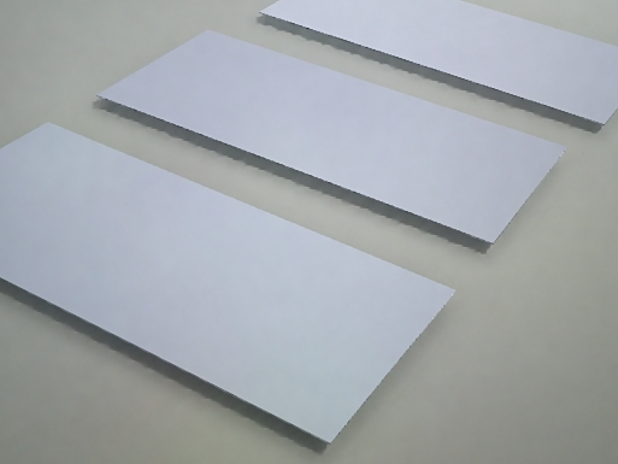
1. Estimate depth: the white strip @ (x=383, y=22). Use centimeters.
22.6 cm
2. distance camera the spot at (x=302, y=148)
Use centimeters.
18.1 cm
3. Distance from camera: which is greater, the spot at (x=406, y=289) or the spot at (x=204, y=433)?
The spot at (x=406, y=289)
